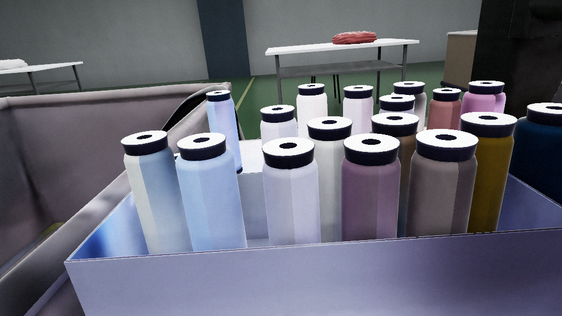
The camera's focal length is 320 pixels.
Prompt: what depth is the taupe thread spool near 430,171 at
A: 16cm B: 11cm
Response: A

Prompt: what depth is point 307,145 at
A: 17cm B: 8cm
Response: A

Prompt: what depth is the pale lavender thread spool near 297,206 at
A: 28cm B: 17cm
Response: B

